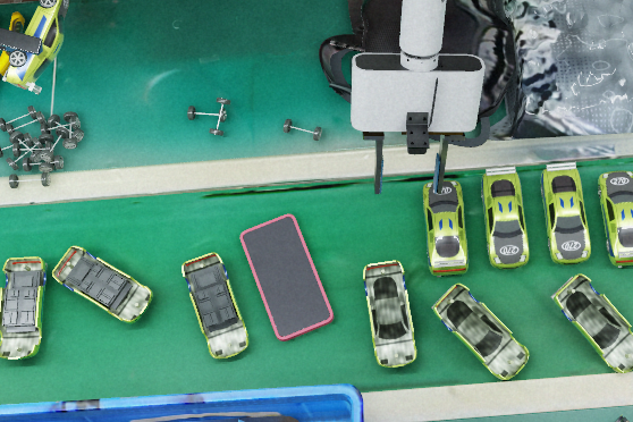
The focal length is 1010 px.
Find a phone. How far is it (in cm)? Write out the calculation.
Position in the image: (295, 281)
Opposite edges: (264, 222), (307, 332)
Size in pixels = √((307 − 264)² + (332 − 222)²) = 118 px
Physical size ≈ 16.9 cm
Distance = focal length × physical size / size in pixels = 1010 × 16.9 / 118 = 144.7 cm
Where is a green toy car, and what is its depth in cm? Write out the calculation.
Position in the image: (568, 218)
Opposite edges: (558, 163), (572, 264)
Size in pixels = √((572 − 558)² + (264 − 163)²) = 102 px
Physical size ≈ 14.1 cm
Distance = focal length × physical size / size in pixels = 1010 × 14.1 / 102 = 139.6 cm
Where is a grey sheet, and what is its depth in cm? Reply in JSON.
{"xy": [607, 75], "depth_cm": 143.7}
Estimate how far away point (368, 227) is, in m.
1.413
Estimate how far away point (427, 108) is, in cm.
125.8
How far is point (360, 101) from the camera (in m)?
1.245
